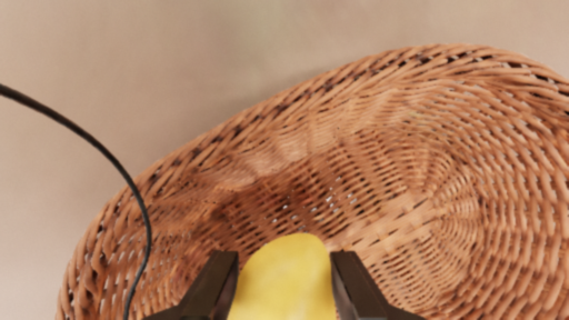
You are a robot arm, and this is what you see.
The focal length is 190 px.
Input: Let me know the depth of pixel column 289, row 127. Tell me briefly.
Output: Estimated at 4.3 in.
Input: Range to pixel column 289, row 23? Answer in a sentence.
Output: It's roughly 7.6 in from the lens.
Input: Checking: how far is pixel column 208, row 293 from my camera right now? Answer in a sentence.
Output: It's roughly 3.3 in from the lens.
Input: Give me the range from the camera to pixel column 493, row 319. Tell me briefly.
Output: Roughly 5.7 in from the viewpoint.
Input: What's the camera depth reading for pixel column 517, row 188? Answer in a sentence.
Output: Its depth is about 5.7 in.
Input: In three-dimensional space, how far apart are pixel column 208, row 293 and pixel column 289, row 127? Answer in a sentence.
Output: That's roughly 3.5 in.
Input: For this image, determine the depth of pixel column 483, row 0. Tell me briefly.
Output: Close to 7.6 in.
